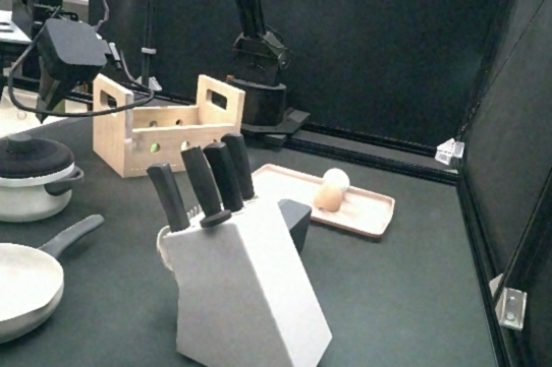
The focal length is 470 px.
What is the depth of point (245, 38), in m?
0.89
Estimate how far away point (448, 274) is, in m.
0.56
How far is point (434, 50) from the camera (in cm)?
96.0
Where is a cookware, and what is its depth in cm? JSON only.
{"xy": [4, 160], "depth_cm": 51.9}
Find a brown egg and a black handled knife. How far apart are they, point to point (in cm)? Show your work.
Brown egg: pixel (332, 200), depth ≈ 66.5 cm
Black handled knife: pixel (221, 157), depth ≈ 33.3 cm
Gap in the image plane ≈ 14.7 cm
Depth gap = 66.5 − 33.3 = 33.2 cm
Total distance = √(gap in the image plane² + depth gap²) = √(14.7² + 33.2²) = 36.3 cm
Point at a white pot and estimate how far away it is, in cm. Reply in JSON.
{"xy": [49, 199], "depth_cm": 54.5}
